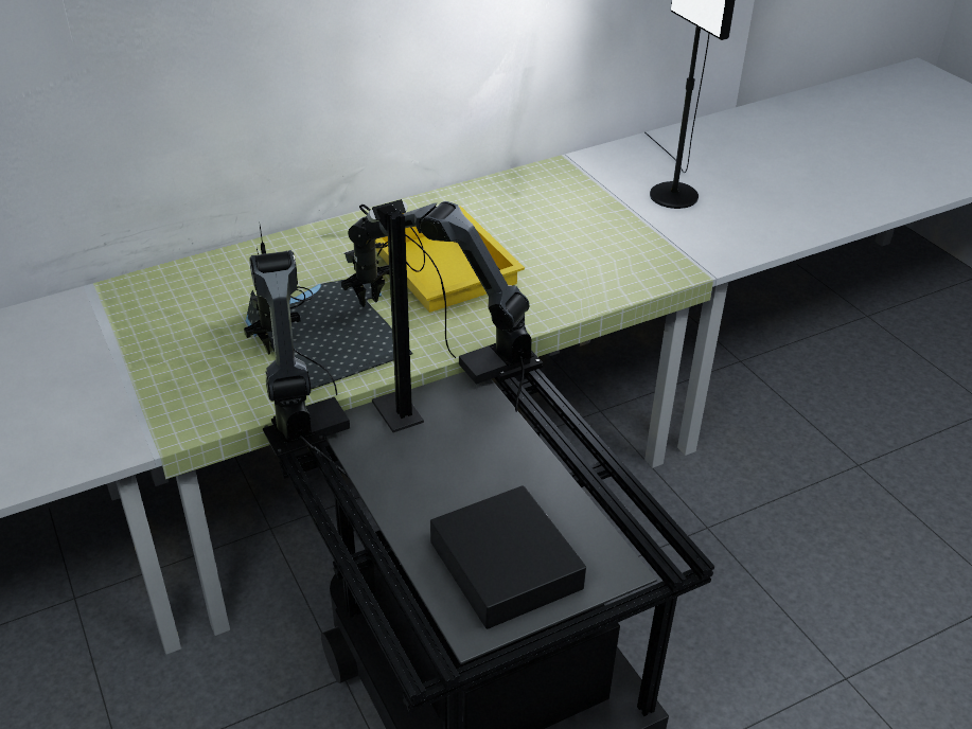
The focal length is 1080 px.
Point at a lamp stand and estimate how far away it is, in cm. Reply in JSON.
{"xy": [702, 5], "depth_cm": 296.4}
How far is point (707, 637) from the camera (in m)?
2.992
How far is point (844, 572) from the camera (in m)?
3.159
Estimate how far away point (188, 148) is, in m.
2.965
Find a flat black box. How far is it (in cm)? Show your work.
Pixel: (516, 568)
Opposite edges: (452, 577), (560, 532)
Apparent size = √((560 - 452)² + (577 - 532)²) = 117 px
Physical size ≈ 24.4 cm
Depth = focal length · physical size / apparent size = 1080 · 24.4 / 117 = 225.2 cm
